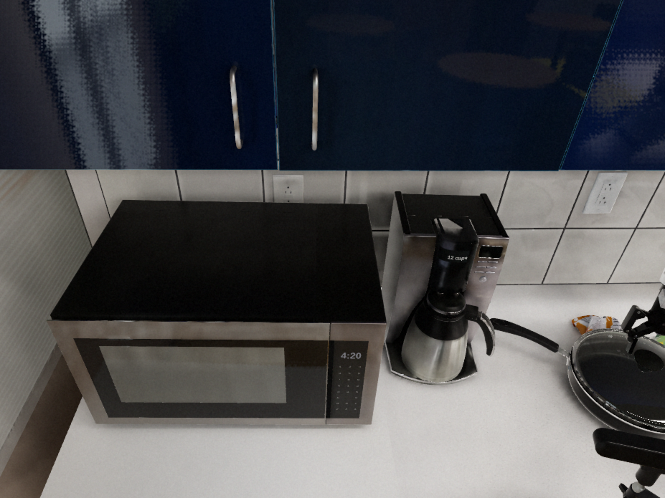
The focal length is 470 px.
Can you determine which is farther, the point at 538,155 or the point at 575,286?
the point at 575,286

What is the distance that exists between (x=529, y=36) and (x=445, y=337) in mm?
613

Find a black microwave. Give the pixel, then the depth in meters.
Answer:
[211, 353], 0.829 meters

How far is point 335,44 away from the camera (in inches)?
23.82

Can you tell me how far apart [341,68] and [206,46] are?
174mm

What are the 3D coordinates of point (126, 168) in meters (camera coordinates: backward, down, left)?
(-0.689, -0.120, 0.305)

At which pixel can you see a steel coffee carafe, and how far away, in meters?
(446, 339), 1.014 meters

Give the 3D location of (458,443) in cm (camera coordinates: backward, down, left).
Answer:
(-97.8, 40.8, -26.4)

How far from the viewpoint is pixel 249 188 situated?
1.138m

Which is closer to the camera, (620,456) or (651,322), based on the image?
(620,456)

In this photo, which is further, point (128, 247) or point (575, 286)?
point (575, 286)

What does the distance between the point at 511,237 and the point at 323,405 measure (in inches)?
27.82

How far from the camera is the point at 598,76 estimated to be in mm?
654

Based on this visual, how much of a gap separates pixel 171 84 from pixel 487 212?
709 millimetres

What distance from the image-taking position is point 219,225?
1009 mm

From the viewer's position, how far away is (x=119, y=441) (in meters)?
0.950

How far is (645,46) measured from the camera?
2.078 feet

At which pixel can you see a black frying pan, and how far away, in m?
(596,409), 1.015 m

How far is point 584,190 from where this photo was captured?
1.207 m

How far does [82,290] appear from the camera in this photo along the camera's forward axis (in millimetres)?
831
